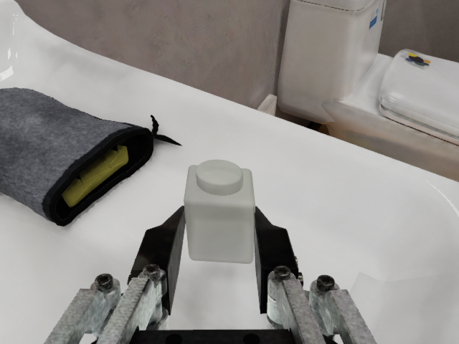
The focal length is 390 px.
The pale gray block — depth, in m? Just the number. 0.174
Is the breadth of the pale gray block smaller than 0.06 metres? Yes or no? Yes.
How long is the pale gray block, in m? Just the number. 0.050
